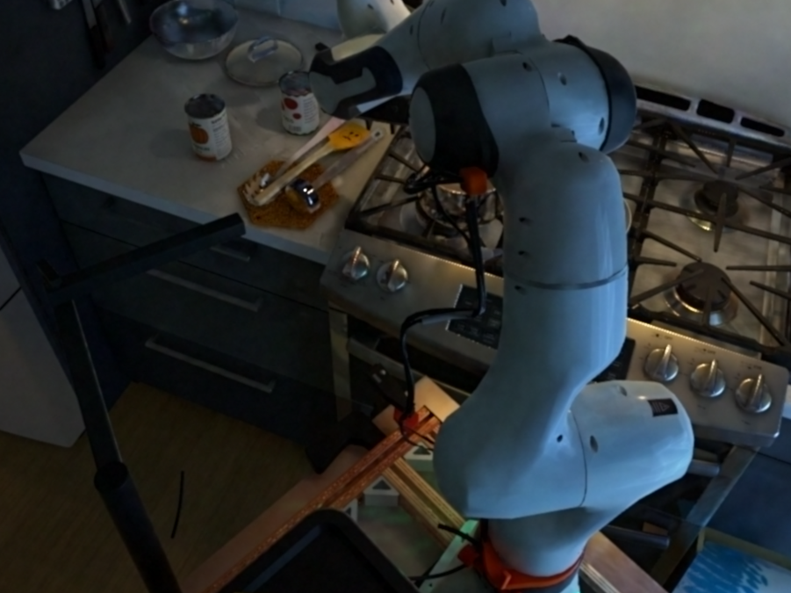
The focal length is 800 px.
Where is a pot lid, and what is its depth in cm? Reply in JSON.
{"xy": [277, 55], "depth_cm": 178.8}
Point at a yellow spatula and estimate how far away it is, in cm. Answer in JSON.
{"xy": [349, 135], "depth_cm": 162.5}
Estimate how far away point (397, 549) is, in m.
1.078
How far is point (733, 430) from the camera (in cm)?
121.2
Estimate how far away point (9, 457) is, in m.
2.072
